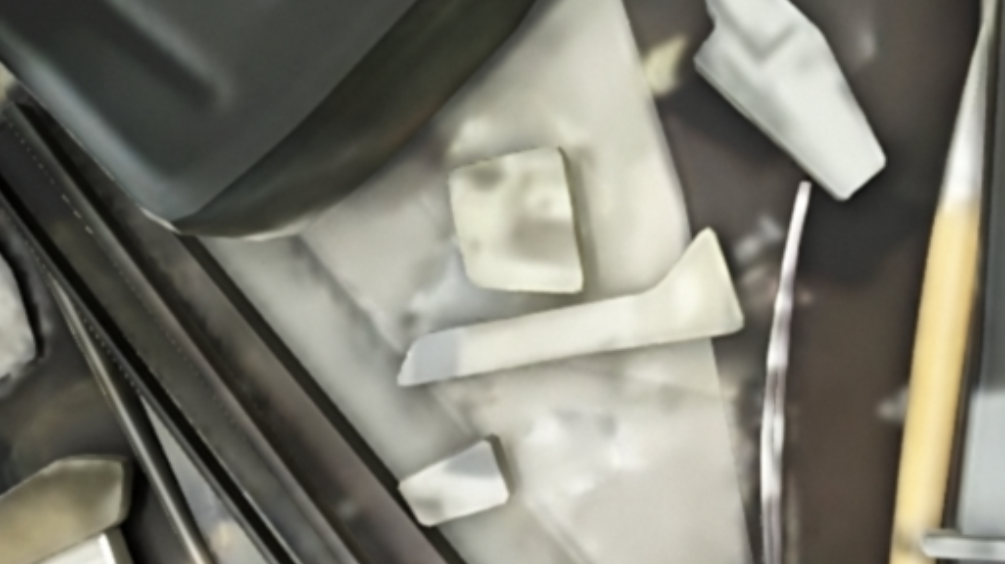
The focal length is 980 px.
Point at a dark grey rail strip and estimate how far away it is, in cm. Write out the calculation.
Pixel: (390, 551)
Endpoints: (189, 459), (303, 366)
Apparent size = √((303 − 189)² + (459 − 366)²) = 147 px
True size ≈ 4.6 cm
Depth = focal length × true size ÷ apparent size = 980 × 4.6 ÷ 147 = 30.7 cm
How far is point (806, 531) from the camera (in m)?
0.324
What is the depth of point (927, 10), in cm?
29.6
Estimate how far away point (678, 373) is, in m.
0.318
